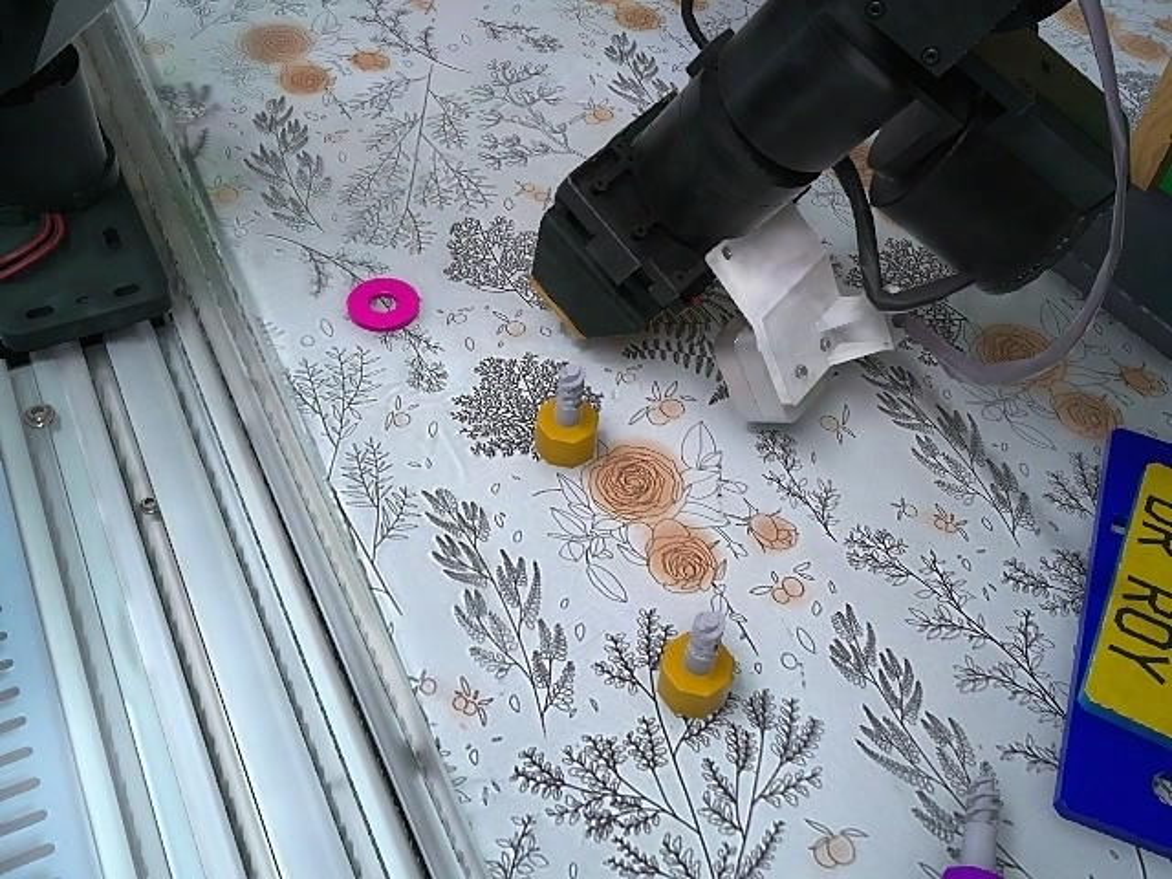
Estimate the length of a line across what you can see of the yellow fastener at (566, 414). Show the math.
Actual size: about 2.4 cm
Edges: (538, 410), (598, 419)
Size in the image = sqrt((598 - 538)^2 + (419 - 410)^2) = 61 px
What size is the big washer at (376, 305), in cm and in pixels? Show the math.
Actual size: about 3.2 cm
Edges: (346, 305), (419, 305)
Size in the image = 419 - 346 = 73 px
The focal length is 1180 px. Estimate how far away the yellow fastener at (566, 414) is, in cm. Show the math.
Depth = focal length * actual size / size in the image = 1180 * 2.4 / 61 = 46.4 cm
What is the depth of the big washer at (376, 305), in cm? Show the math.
Depth = focal length * actual size / size in the image = 1180 * 3.2 / 73 = 51.7 cm
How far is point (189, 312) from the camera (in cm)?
52.2
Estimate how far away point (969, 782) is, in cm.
39.8
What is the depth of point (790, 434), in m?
0.495
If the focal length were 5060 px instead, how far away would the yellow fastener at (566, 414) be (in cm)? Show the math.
Depth = focal length * actual size / size in the image = 5060 * 2.4 / 61 = 199.1 cm
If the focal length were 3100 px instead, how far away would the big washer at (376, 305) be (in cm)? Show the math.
Depth = focal length * actual size / size in the image = 3100 * 3.2 / 73 = 135.9 cm
